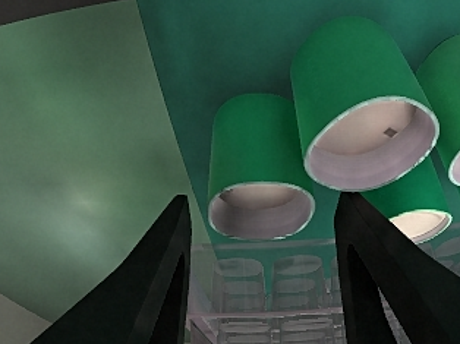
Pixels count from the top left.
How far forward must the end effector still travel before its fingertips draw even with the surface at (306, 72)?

Around 1 centimeter forward.

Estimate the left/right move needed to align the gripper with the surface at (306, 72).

That's 1 centimeter to the right.

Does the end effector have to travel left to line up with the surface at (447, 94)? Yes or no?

no

